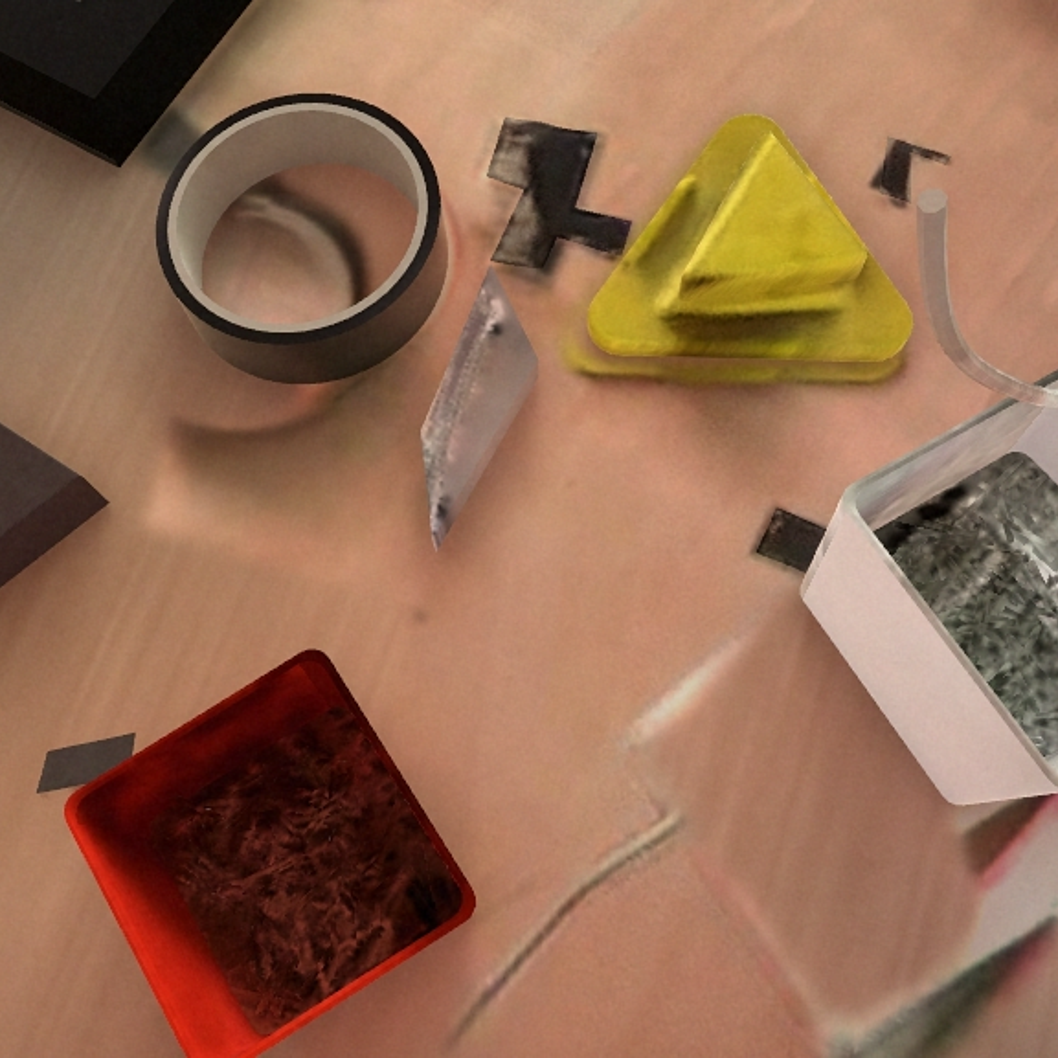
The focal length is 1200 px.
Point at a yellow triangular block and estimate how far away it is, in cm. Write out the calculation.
Position in the image: (700, 283)
Edges: (657, 212), (858, 361)
Size in pixels = √((858 − 657)² + (361 − 212)²) = 250 px
Physical size ≈ 7.7 cm
Distance = focal length × physical size / size in pixels = 1200 × 7.7 / 250 = 37.0 cm
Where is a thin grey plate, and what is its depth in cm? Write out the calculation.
Position in the image: (471, 408)
Edges: (435, 396), (508, 427)
Size in pixels = √((508 − 435)² + (427 − 396)²) = 79 px
Physical size ≈ 2.4 cm
Distance = focal length × physical size / size in pixels = 1200 × 2.4 / 79 = 36.5 cm
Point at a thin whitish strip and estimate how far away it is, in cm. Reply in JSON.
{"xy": [967, 360], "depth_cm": 20.7}
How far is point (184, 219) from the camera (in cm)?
38.3
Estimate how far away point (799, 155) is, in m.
0.378
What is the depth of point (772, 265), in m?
0.352
